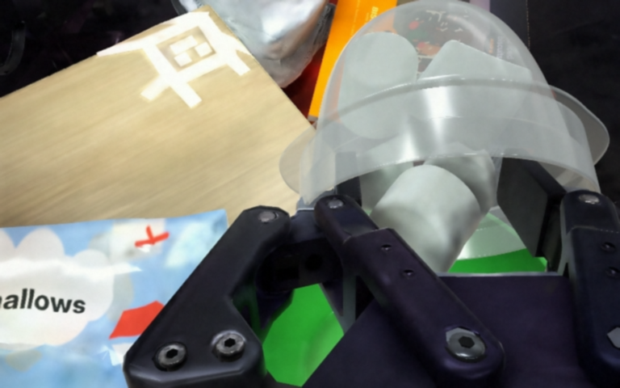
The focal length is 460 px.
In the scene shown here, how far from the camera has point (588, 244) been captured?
0.094 meters

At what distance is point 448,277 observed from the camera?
3.86 inches

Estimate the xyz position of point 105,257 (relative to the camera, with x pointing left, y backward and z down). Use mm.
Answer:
(99, -220, 31)

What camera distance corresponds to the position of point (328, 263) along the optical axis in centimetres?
12.3

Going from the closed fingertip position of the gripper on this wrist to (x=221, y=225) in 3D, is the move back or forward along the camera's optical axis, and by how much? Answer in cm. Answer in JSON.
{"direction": "forward", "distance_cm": 9.0}

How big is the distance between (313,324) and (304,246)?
0.153 m

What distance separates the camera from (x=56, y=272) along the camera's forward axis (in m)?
0.211

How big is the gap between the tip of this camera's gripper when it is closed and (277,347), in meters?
0.127

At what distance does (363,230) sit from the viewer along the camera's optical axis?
105 millimetres

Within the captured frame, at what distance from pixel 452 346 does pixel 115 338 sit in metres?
0.178

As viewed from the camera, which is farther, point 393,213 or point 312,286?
point 312,286

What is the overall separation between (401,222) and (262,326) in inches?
1.89

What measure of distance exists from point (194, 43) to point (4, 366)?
0.939 feet

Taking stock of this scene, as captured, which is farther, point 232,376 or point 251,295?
point 251,295

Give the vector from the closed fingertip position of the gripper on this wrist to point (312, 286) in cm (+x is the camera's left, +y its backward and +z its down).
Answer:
(4.1, -8.5, 6.0)

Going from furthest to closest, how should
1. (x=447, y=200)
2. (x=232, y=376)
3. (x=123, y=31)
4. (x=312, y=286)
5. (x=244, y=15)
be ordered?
(x=123, y=31), (x=244, y=15), (x=312, y=286), (x=447, y=200), (x=232, y=376)

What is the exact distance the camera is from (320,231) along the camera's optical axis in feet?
0.395

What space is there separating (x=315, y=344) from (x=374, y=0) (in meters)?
0.516

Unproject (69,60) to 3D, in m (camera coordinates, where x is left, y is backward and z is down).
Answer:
(0.682, -1.289, -0.378)

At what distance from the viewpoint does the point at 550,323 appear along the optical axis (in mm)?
84

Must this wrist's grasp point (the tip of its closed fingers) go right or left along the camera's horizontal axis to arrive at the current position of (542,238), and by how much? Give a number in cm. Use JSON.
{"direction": "right", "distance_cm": 2.5}

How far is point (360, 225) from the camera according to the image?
0.365ft

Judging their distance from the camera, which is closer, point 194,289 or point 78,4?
point 194,289

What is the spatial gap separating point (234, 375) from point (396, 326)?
1.17 inches

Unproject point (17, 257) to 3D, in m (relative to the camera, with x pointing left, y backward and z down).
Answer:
(0.135, -0.211, 0.029)

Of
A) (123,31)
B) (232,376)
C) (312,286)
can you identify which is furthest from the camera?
(123,31)

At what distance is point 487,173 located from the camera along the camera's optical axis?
0.151 m
